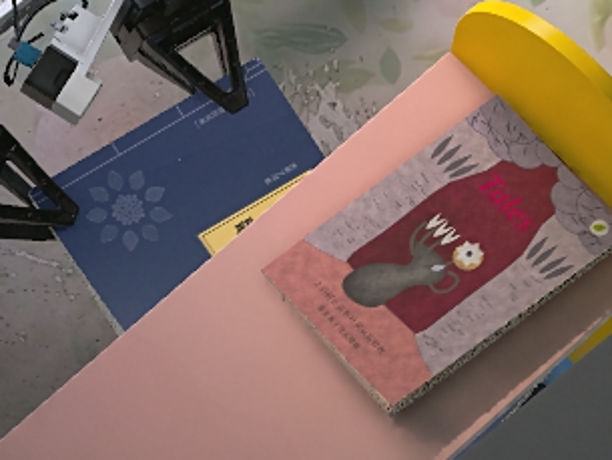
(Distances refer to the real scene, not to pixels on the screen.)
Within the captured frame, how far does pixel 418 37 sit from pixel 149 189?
1.216ft

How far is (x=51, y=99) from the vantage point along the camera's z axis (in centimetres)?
403.8

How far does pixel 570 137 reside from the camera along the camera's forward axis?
12.563ft

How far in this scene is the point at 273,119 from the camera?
4066 millimetres

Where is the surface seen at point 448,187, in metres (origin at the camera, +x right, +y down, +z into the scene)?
(0.091, -0.027, 3.843)

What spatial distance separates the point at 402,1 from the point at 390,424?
636 mm

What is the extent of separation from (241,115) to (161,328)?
302 mm

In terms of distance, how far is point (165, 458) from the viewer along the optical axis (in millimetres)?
3766

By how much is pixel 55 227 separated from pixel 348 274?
0.289 metres

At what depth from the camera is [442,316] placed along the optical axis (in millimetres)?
3801

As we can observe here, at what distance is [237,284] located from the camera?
381.6 cm

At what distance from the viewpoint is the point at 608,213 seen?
383.7cm

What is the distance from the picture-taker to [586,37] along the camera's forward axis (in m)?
4.352

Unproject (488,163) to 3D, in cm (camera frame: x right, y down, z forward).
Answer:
(11.7, -4.3, 385.1)

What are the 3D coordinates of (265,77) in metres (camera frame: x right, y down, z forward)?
(-0.027, -0.104, 4.074)

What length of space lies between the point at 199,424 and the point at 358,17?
0.640 meters

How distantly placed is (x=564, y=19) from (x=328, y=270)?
594 mm

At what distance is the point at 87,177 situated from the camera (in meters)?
4.040
